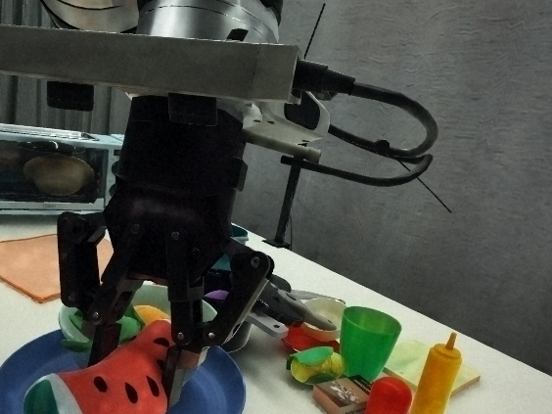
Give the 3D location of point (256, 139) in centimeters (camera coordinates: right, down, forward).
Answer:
(-1.2, -3.9, 26.2)

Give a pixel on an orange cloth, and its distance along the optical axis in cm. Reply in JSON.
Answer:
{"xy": [40, 262], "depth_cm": 75.4}

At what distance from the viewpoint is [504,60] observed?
3.290 ft

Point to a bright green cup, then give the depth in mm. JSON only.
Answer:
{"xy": [371, 334], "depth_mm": 547}

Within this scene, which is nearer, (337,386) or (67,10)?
(67,10)

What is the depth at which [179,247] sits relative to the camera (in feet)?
0.806

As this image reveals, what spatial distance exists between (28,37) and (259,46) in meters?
0.101

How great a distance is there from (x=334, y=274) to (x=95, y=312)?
2.591 ft

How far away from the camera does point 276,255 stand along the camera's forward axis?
105.8cm

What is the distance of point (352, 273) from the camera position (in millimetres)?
1275

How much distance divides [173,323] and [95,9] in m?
0.206

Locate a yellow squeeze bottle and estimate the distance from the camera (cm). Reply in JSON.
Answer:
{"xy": [424, 413], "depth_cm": 50.9}

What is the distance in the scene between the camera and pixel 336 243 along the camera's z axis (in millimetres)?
1299

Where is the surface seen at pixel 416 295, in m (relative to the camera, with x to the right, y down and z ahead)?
(0.343, 0.222, 1.117)

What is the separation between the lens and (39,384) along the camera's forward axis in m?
0.174

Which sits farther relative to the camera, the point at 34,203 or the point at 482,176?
the point at 482,176

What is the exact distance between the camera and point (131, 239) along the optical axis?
0.251 meters

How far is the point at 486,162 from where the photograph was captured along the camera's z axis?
102.4cm

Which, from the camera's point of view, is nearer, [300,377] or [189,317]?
[189,317]

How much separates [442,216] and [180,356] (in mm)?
944
